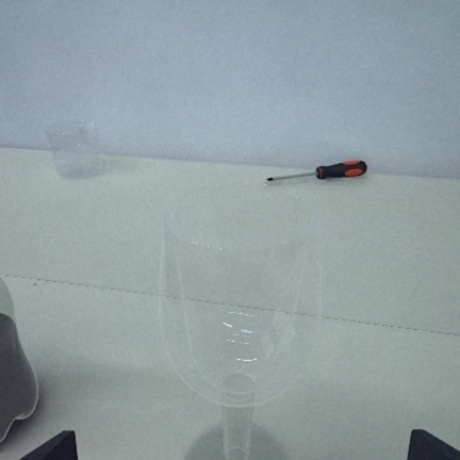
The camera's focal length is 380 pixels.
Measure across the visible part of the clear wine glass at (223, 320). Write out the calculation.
True size ≈ 6.1 cm
Endpoints: (159, 320), (320, 320)
Apparent size = 320 - 159 = 161 px
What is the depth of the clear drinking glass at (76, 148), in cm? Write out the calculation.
True size ≈ 7.6 cm
Endpoints: (51, 151), (99, 147)
Apparent size = √((99 - 51)² + (151 - 147)²) = 48 px
Depth = focal length × true size / apparent size = 380 × 7.6 / 48 = 60.2 cm
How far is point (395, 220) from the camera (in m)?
0.515
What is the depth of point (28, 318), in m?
0.342
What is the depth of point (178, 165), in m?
0.700
